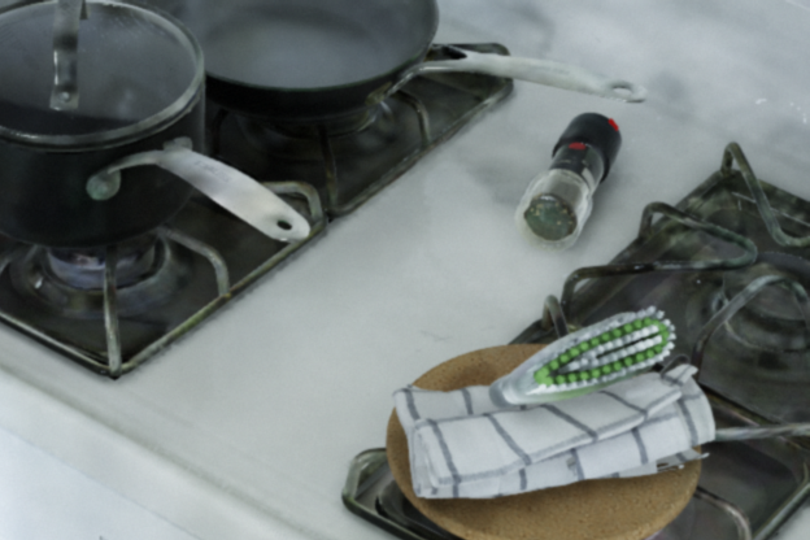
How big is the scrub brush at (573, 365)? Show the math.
Physical size ≈ 11.2 cm
Edges: (490, 399), (673, 326)
Size in the image = √((673 − 490)² + (399 − 326)²) = 197 px
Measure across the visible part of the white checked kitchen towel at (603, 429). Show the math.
Physical size ≈ 17.4 cm
Edges: (409, 444), (713, 422)
Size in the image = √((713 − 409)² + (444 − 422)²) = 305 px
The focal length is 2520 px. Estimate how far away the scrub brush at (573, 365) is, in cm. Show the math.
Distance = focal length × physical size ÷ size in the image = 2520 × 11.2 ÷ 197 = 143.3 cm
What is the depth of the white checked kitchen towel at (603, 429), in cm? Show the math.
Distance = focal length × physical size ÷ size in the image = 2520 × 17.4 ÷ 305 = 143.8 cm
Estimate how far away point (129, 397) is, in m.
1.56
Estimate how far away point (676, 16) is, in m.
1.80
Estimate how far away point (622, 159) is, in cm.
176.7
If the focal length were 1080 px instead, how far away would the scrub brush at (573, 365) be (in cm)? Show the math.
Distance = focal length × physical size ÷ size in the image = 1080 × 11.2 ÷ 197 = 61.4 cm
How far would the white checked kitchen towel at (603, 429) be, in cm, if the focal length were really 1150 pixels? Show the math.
Distance = focal length × physical size ÷ size in the image = 1150 × 17.4 ÷ 305 = 65.6 cm
